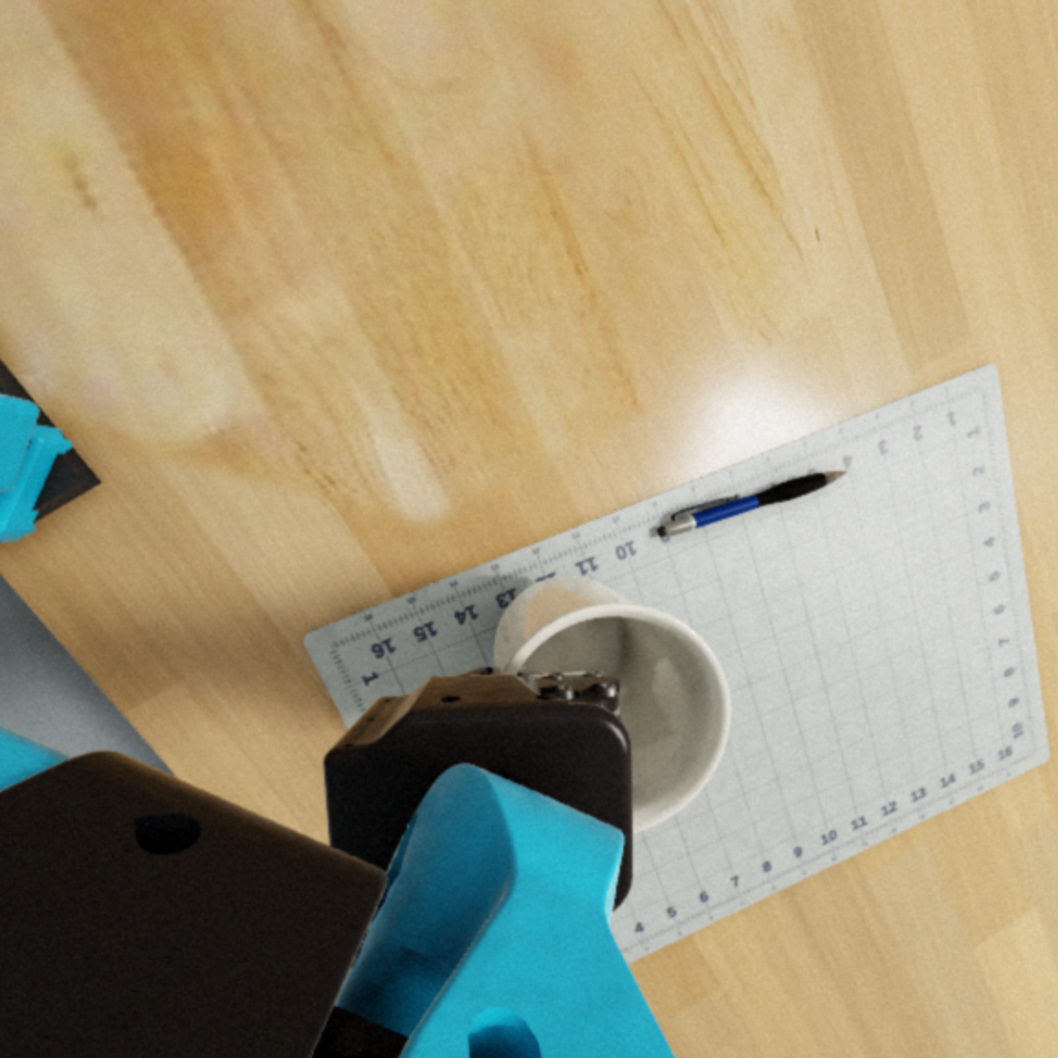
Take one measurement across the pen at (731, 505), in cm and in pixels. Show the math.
Actual size ≈ 12.2 cm
Edge pixels: (656, 529), (845, 471)
Size in the image = √((845 − 656)² + (529 − 471)²) = 198 px
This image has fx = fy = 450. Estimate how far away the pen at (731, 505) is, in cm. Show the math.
Distance = focal length × actual size ÷ size in the image = 450 × 12.2 ÷ 198 = 27.7 cm
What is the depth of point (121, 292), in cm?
21.3
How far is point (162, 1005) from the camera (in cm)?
2.5
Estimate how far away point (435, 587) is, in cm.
25.5
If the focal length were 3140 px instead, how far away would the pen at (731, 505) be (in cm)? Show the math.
Distance = focal length × actual size ÷ size in the image = 3140 × 12.2 ÷ 198 = 193.5 cm
